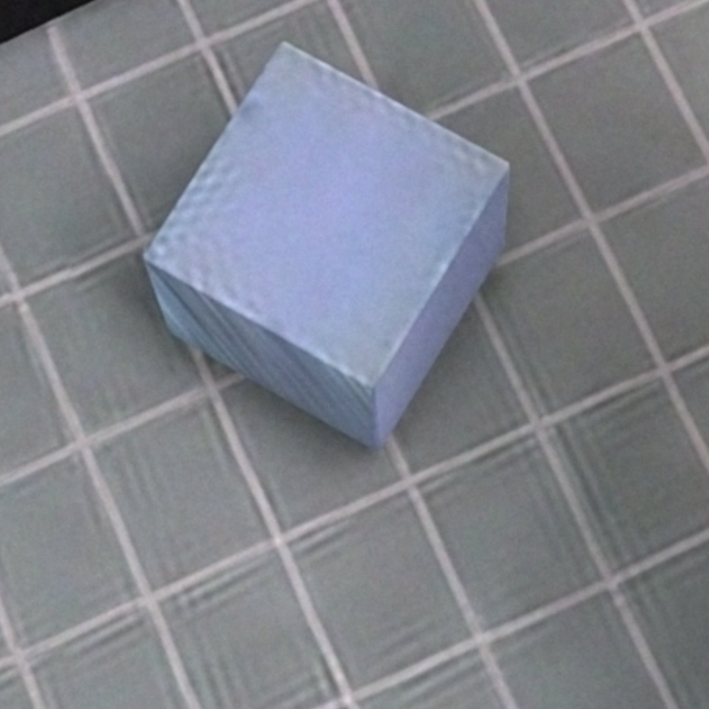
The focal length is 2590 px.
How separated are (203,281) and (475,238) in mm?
73

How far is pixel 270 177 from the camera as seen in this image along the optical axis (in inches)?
26.35

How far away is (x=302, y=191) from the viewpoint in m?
0.668

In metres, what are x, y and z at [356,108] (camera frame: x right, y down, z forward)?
(0.001, -0.064, 0.674)

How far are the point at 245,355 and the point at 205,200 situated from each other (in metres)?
0.052

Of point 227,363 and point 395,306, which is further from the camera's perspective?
point 227,363

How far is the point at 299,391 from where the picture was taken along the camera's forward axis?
70.4 centimetres

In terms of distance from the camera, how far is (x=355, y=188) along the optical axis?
0.668 meters

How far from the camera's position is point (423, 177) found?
0.668m

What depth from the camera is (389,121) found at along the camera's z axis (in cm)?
67.2

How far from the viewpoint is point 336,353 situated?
656mm

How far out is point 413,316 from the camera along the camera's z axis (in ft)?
2.159

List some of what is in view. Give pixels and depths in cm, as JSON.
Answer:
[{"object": "blue cube block", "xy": [306, 181], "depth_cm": 66.9}]

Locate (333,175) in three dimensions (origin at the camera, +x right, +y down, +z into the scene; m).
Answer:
(-0.005, -0.046, 0.669)

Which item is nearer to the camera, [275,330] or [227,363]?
[275,330]

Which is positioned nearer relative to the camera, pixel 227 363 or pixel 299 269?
pixel 299 269

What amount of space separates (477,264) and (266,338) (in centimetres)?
7.0

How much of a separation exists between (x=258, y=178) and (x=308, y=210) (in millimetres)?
16
